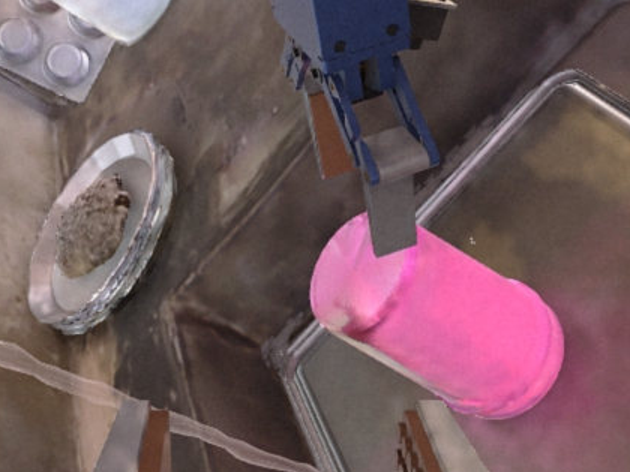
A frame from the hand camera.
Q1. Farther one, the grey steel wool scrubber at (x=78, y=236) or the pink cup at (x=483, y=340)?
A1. the grey steel wool scrubber

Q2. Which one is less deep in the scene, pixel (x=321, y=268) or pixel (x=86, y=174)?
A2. pixel (x=321, y=268)

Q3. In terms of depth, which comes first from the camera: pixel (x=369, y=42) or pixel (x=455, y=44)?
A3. pixel (x=369, y=42)

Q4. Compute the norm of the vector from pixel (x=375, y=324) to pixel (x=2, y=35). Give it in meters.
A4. around 0.837 m

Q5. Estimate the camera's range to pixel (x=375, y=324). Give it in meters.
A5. around 0.435 m

